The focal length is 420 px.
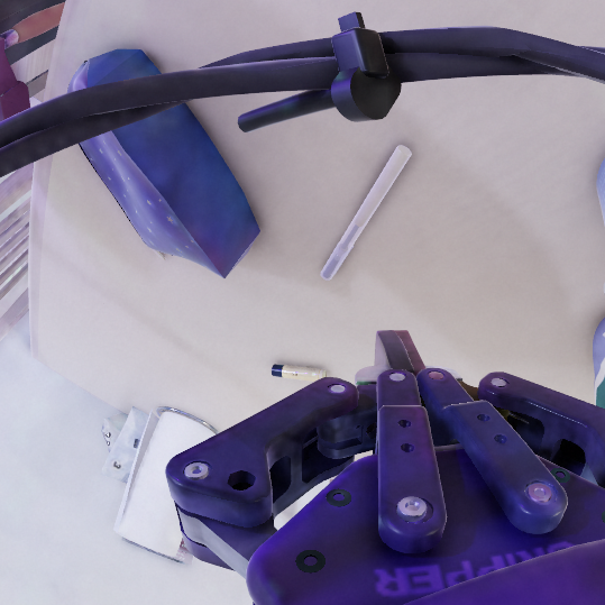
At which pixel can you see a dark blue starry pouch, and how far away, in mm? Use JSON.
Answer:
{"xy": [194, 225], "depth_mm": 281}

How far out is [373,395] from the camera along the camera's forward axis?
12.1cm

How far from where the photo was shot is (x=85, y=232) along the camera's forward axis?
1.390 feet

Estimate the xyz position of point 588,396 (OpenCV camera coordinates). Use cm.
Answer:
(32.7, 11.0, 39.6)

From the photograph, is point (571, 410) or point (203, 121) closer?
point (571, 410)

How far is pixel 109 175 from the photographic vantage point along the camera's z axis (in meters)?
0.318

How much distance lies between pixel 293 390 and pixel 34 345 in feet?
2.214

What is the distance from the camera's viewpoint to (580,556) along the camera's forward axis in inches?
1.25

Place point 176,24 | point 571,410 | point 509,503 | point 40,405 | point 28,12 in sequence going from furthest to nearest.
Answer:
1. point 40,405
2. point 28,12
3. point 176,24
4. point 571,410
5. point 509,503

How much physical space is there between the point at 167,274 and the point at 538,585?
44.6cm

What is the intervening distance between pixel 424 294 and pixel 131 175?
251 mm

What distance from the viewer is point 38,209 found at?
0.416 meters

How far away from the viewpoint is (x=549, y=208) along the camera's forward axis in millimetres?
245

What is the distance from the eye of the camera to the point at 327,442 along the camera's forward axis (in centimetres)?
11.8

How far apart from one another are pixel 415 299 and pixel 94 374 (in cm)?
74.8

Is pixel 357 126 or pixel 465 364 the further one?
pixel 465 364

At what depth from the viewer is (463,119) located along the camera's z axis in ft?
0.722

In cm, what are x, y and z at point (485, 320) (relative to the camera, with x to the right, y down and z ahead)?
(16.3, 1.7, 35.2)

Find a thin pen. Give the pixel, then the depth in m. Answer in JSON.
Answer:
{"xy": [364, 218], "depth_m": 0.290}
